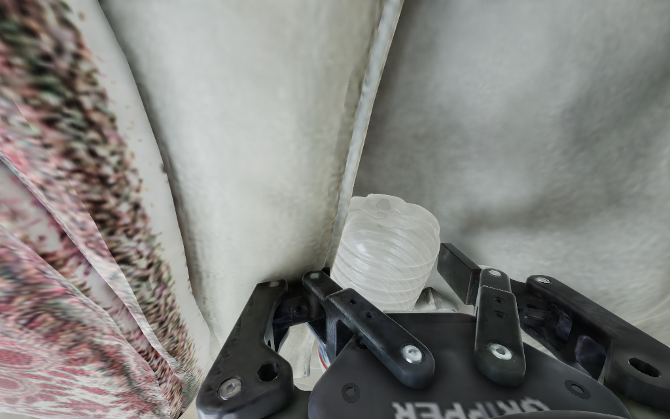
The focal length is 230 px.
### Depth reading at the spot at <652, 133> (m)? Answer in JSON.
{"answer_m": 0.114}

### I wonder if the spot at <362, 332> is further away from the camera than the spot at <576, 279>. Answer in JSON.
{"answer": false}

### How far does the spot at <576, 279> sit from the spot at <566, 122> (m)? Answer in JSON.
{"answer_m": 0.110}

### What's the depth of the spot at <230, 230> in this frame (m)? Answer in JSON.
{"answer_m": 0.088}

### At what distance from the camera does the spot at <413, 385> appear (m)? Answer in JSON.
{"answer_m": 0.062}

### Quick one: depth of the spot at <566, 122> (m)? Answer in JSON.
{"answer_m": 0.111}

